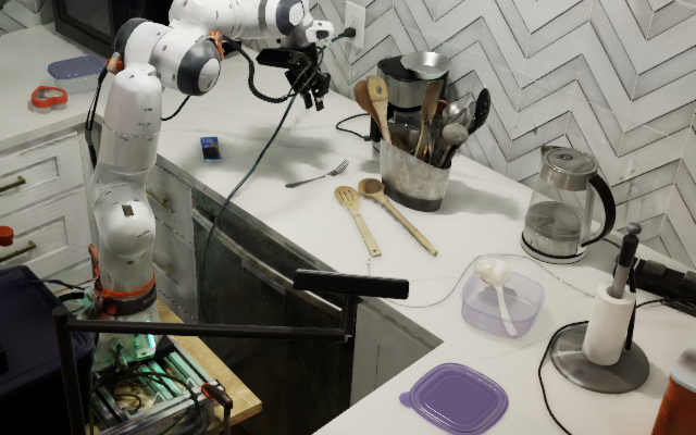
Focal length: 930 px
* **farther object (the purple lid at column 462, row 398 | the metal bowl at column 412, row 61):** the metal bowl
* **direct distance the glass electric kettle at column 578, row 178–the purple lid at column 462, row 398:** 0.6 metres
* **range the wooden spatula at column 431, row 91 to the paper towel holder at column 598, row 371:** 0.8 metres
